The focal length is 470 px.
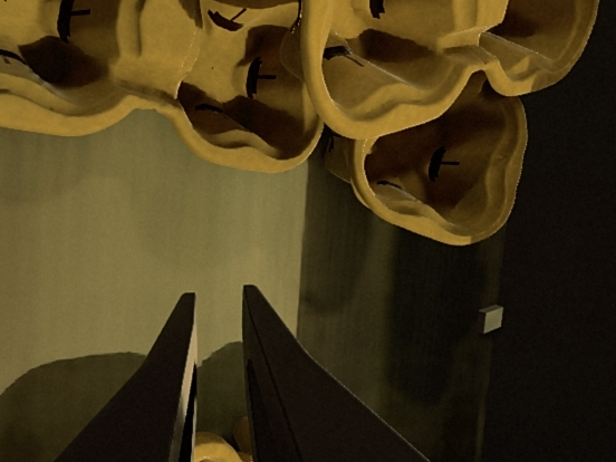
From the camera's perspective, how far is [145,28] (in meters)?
0.18

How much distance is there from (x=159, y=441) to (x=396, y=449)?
0.096 feet

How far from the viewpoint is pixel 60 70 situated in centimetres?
19.2

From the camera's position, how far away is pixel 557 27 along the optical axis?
11.64 inches

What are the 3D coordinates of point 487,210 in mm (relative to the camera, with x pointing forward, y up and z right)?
(304, 14, 99)

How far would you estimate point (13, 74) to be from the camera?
14.9 centimetres

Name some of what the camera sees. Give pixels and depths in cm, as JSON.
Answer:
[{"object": "tan cup carrier", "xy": [523, 41], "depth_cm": 30.2}]

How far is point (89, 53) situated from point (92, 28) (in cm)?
1.1

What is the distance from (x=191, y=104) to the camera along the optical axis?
24.7 centimetres

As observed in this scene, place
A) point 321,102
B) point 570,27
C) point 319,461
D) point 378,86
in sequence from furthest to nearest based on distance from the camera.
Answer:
point 570,27 → point 378,86 → point 321,102 → point 319,461

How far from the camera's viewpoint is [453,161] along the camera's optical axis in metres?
0.32

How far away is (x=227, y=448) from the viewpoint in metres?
0.25

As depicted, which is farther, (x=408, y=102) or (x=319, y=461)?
(x=408, y=102)

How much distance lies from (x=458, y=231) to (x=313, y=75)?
6.48 inches

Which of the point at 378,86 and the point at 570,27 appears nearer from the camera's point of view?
the point at 378,86

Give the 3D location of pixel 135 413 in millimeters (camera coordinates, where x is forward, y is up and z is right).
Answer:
(66, -26, -25)

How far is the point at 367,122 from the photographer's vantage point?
0.19 m
